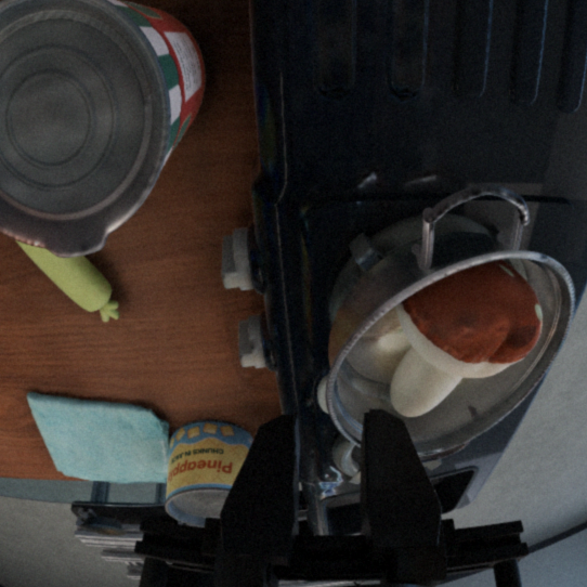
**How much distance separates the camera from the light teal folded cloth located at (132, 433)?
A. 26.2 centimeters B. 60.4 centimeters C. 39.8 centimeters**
A. 26.2 centimeters

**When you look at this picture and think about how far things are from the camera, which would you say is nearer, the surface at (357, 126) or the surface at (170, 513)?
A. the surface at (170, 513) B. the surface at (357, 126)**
B. the surface at (357, 126)

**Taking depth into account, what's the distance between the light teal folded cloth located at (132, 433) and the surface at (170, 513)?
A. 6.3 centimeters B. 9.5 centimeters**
A. 6.3 centimeters

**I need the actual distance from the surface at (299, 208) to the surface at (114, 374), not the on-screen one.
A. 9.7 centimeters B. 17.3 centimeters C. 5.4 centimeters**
B. 17.3 centimeters

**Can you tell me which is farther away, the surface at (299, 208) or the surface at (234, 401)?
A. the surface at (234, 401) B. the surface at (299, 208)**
A. the surface at (234, 401)

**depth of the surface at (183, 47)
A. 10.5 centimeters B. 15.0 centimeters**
A. 10.5 centimeters

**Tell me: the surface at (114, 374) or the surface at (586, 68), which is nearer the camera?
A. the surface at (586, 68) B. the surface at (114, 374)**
A. the surface at (586, 68)

